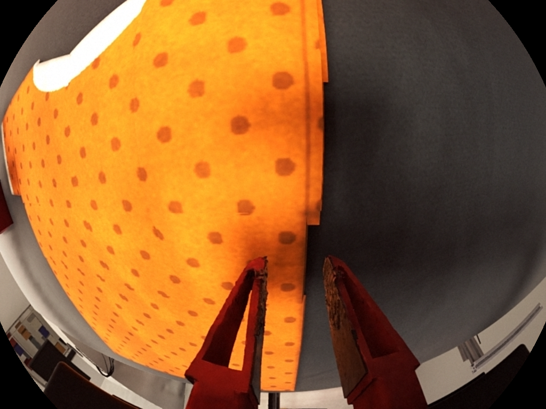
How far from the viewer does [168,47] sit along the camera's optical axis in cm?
6.4

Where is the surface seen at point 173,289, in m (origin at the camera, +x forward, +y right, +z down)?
(0.122, -0.069, 0.059)

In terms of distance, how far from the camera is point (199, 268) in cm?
11.0

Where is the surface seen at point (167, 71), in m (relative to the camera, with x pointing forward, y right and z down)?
(0.069, -0.047, -0.059)

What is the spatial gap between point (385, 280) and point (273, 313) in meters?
0.079

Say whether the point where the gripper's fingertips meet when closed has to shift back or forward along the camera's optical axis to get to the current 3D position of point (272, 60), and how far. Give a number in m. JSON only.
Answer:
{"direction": "back", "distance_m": 0.030}

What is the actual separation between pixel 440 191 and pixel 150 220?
0.169m

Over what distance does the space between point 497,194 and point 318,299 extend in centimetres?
16.3

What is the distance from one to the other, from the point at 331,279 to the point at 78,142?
165 millimetres

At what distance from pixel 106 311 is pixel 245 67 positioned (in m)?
0.258

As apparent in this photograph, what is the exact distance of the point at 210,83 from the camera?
0.235 ft

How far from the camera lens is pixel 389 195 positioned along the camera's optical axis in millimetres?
95

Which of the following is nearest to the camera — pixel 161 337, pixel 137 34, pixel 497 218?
pixel 137 34

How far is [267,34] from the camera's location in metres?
0.063

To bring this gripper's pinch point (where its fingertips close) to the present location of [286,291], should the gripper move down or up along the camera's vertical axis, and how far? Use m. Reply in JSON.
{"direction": "down", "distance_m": 0.019}

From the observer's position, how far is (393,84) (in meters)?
0.075

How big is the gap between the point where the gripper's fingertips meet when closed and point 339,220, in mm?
34

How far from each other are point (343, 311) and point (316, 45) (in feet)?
0.325

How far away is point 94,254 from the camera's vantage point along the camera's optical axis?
11.9 cm

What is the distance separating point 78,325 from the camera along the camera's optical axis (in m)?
0.209

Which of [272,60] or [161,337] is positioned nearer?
[272,60]

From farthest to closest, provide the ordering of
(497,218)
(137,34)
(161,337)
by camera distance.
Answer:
(161,337) → (497,218) → (137,34)

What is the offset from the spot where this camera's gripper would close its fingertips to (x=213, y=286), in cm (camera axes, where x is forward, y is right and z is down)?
(1.9, -4.9, 1.9)

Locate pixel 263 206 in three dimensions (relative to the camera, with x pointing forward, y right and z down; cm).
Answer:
(9.1, -0.4, 0.1)

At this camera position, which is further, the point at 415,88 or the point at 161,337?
the point at 161,337

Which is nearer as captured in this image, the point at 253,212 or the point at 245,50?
the point at 245,50

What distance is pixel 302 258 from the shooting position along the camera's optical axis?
0.102 m
